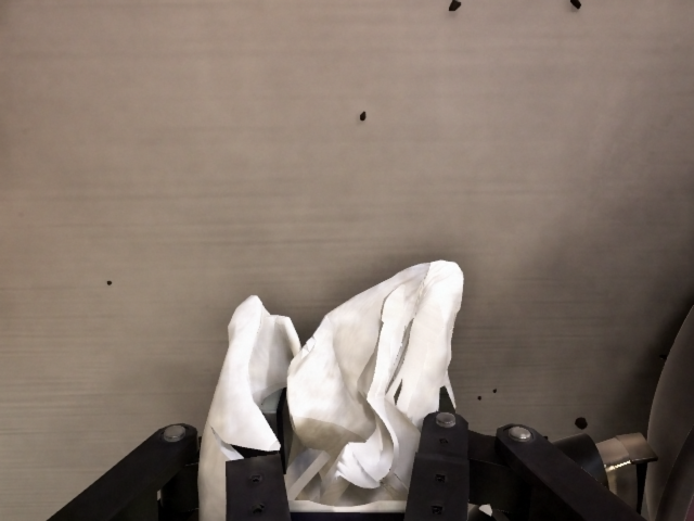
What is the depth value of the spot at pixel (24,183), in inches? about 5.9 inches
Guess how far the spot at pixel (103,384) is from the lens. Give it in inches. about 7.3 inches
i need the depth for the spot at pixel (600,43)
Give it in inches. about 5.4 inches
